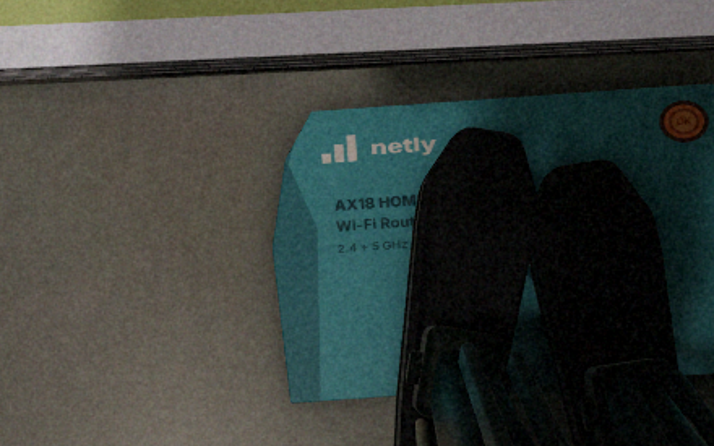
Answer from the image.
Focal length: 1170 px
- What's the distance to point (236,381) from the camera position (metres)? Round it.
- About 0.88 metres
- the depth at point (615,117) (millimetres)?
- About 881 millimetres
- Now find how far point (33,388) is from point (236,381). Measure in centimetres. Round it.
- About 15 centimetres
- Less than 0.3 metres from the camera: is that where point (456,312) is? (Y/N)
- N
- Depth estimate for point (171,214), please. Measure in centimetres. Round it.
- About 89 centimetres
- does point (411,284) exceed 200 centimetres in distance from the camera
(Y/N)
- N
